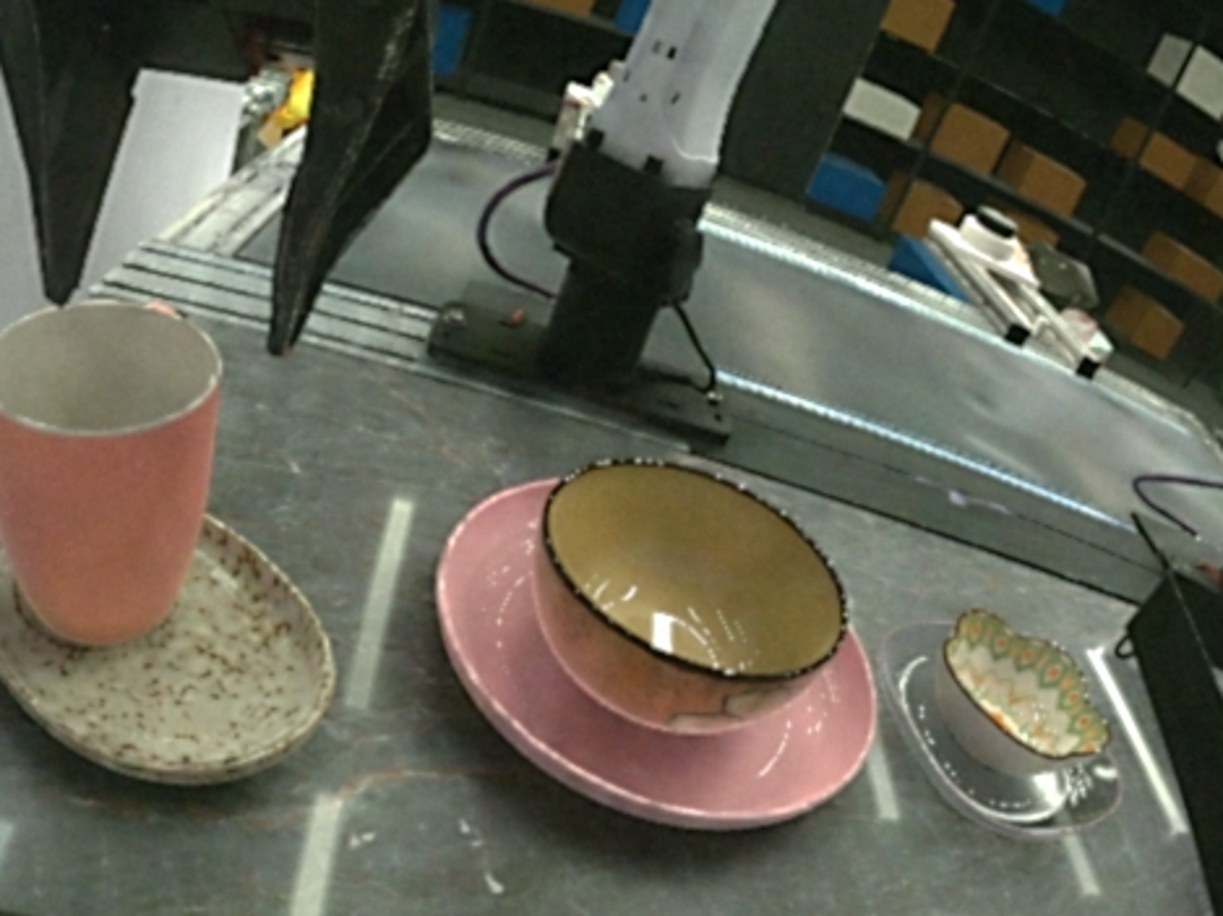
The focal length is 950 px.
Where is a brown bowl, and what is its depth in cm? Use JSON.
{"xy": [705, 598], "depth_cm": 43.8}
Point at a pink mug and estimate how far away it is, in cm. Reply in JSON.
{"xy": [118, 413], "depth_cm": 32.2}
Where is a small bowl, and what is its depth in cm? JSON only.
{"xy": [1044, 716], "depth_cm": 46.1}
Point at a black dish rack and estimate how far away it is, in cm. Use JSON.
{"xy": [1219, 810], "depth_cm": 40.6}
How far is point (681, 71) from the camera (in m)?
0.443
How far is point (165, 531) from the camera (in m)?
0.285
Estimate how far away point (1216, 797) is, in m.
0.412
